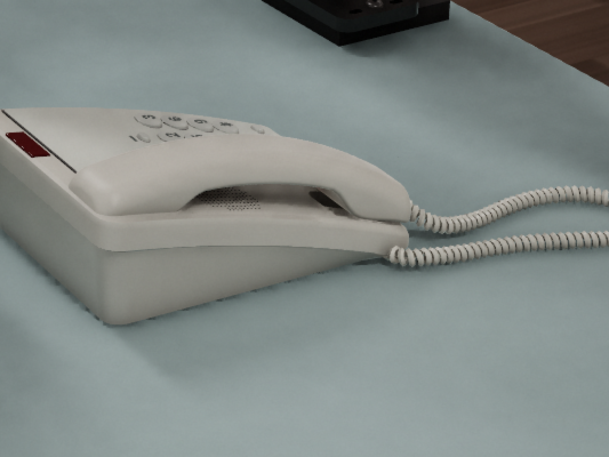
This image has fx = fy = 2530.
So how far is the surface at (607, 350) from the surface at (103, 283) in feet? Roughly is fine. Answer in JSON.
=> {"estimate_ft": 1}
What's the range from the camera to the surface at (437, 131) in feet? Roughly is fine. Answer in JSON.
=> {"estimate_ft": 5}
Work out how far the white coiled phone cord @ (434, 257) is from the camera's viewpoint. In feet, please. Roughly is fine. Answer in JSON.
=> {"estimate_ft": 5}
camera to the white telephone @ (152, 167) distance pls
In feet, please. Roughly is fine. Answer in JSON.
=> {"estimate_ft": 5}
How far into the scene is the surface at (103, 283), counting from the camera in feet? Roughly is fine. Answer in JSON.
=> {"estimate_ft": 5}
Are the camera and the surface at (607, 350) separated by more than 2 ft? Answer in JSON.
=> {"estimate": true}
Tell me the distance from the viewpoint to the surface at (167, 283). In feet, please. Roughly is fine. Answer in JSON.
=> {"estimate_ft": 5}
